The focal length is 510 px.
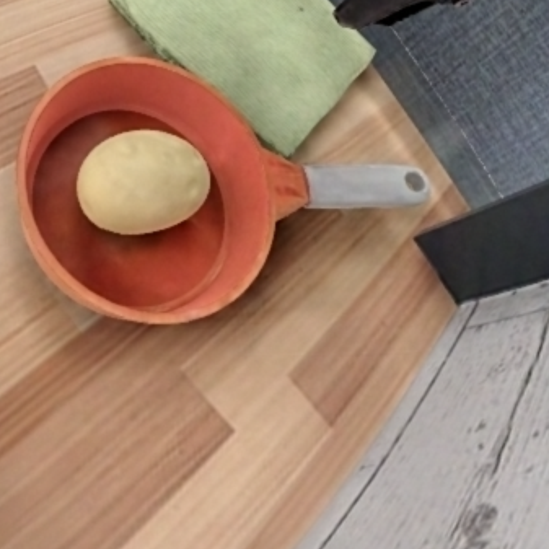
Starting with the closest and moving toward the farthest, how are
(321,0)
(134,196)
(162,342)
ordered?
(134,196) < (162,342) < (321,0)

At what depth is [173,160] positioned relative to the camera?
148mm

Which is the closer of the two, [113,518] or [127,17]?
[113,518]

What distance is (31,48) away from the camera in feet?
0.54

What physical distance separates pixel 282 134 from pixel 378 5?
0.07 m

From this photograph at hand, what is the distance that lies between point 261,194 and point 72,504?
122mm

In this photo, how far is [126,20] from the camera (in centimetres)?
18.5

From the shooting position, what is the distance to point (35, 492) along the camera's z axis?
136 millimetres

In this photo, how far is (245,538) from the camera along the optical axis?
0.17 metres

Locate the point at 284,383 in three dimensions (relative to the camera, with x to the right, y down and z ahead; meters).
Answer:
(0.003, 0.041, 0.192)

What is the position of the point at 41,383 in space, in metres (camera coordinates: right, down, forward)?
(-0.071, 0.035, 0.146)

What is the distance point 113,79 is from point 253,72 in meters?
0.06

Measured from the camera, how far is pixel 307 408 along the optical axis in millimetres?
194

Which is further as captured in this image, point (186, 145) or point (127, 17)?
point (127, 17)

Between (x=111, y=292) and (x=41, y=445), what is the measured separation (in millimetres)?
54

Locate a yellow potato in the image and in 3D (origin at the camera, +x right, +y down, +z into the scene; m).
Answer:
(140, 197), at (-0.038, -0.021, 0.142)

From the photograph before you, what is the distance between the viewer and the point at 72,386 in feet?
0.49

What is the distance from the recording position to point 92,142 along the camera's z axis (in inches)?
6.61
